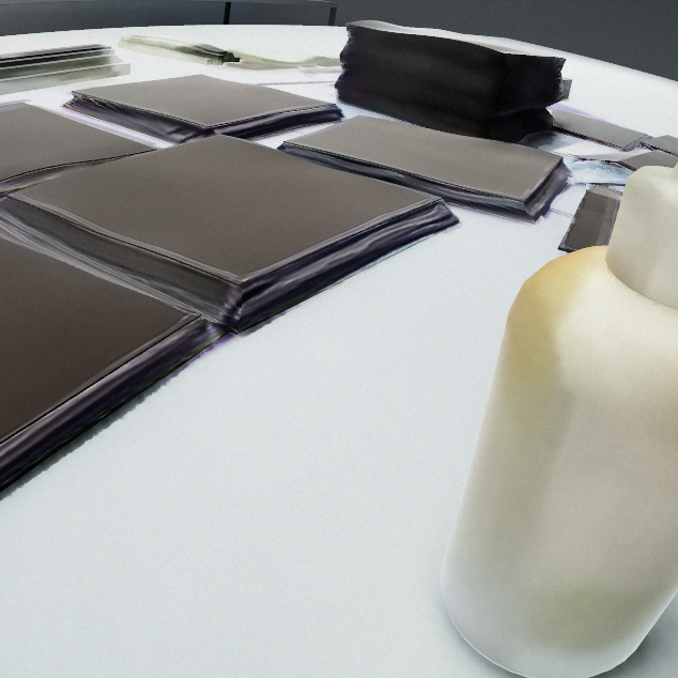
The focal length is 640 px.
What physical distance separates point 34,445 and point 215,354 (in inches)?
3.45

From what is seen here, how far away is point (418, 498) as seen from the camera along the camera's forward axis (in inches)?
7.76

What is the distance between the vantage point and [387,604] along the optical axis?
0.161 m

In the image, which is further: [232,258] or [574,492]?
[232,258]

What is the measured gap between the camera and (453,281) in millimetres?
338

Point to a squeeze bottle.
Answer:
(594, 417)

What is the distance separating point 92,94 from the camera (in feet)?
1.890

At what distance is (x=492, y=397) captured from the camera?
13.0cm

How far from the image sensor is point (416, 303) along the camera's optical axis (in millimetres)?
312

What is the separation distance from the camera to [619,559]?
111 millimetres

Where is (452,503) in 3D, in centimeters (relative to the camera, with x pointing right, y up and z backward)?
(3.5, -5.2, -19.7)

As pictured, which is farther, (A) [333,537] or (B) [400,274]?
(B) [400,274]

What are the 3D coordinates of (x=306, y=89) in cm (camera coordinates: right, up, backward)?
(-4.8, 32.8, -80.5)

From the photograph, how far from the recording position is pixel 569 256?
4.87 inches

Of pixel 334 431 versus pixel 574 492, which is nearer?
pixel 574 492

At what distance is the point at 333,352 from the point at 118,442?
0.325ft

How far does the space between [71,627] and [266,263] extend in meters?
0.186

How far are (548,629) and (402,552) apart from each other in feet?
0.188
